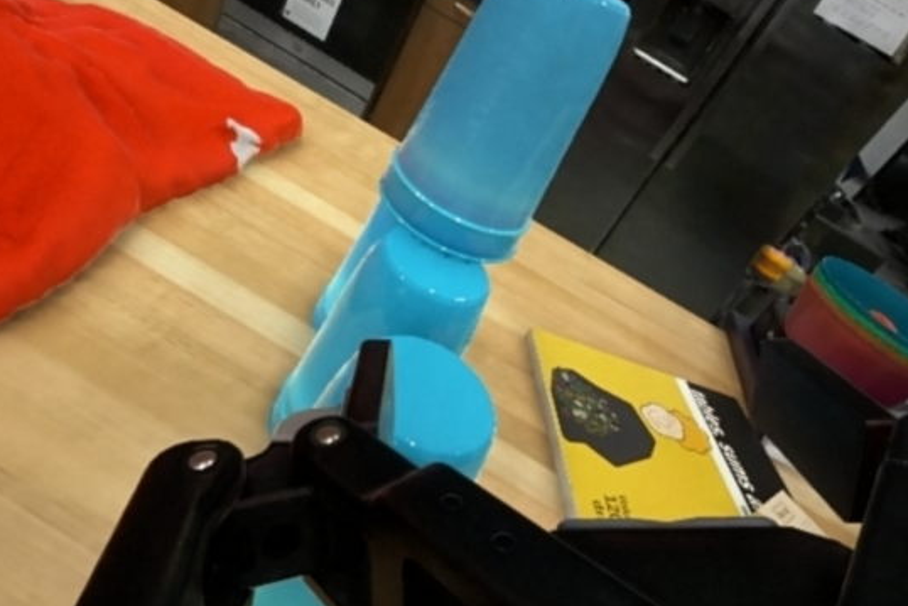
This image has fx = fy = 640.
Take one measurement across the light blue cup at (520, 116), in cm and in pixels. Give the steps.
Real size ≈ 6.1 cm
Edges: (440, 76), (570, 142)
Apparent size = √((570 - 440)² + (142 - 76)²) = 146 px
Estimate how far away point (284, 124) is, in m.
0.512
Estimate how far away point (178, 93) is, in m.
0.486
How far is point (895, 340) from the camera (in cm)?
46.8
